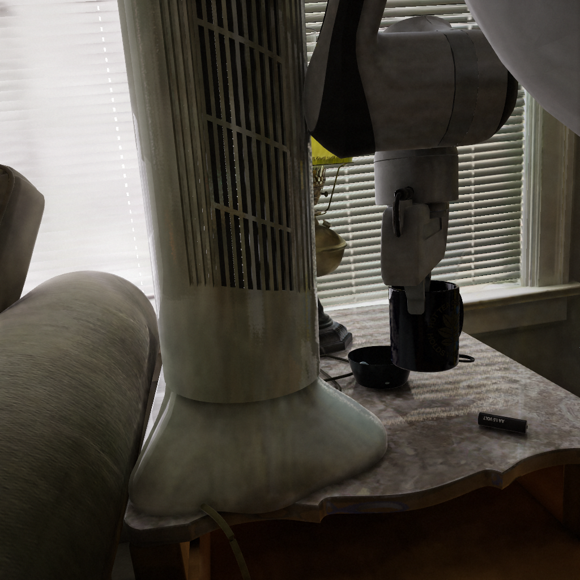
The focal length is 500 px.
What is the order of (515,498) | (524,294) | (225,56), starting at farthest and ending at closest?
(524,294)
(515,498)
(225,56)

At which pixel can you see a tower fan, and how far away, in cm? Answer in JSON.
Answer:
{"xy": [199, 148], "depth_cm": 40.0}

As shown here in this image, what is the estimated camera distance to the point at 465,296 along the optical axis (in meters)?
1.242

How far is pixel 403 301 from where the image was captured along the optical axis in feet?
1.879

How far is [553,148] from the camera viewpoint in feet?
3.891

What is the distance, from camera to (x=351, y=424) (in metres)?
0.508

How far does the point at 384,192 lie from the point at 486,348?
40.2 cm

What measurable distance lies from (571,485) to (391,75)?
1.528 ft

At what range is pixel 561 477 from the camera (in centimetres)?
55.6

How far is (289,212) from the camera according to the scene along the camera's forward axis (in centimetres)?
43.1

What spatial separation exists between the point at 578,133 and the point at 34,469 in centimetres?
42.0

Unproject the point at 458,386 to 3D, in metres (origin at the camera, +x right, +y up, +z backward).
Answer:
(0.226, -0.130, -0.668)

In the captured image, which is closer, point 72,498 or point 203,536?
point 72,498

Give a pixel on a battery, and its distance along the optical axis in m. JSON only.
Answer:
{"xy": [498, 423], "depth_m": 0.547}

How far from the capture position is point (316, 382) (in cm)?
50.7

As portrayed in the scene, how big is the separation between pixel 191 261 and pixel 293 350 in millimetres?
123

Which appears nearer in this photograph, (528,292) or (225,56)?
(225,56)

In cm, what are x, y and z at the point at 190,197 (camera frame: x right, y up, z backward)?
(-8.3, 7.7, -41.4)

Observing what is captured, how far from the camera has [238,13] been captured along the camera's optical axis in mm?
380
